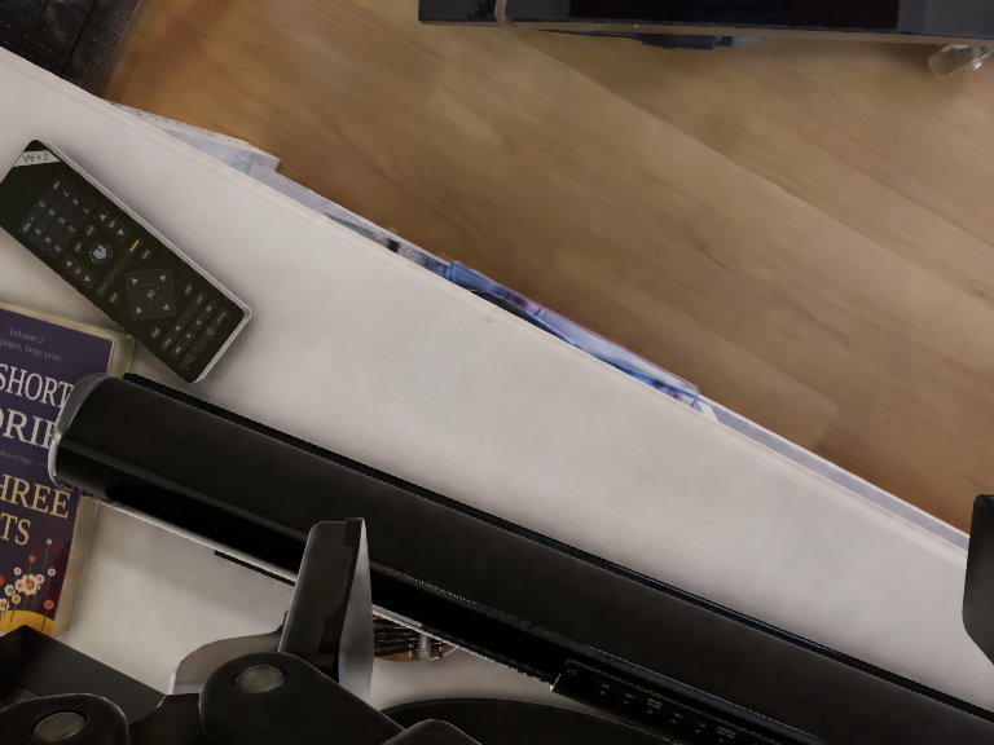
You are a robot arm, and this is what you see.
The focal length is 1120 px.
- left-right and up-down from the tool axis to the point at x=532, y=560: 1 cm right, 20 cm down.
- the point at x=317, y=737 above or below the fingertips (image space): Below.
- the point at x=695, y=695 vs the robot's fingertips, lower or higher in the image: Lower.
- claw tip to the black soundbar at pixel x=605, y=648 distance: 42 cm.
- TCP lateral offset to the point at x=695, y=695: 9 cm right.
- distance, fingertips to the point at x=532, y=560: 43 cm.
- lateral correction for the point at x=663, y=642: Right.
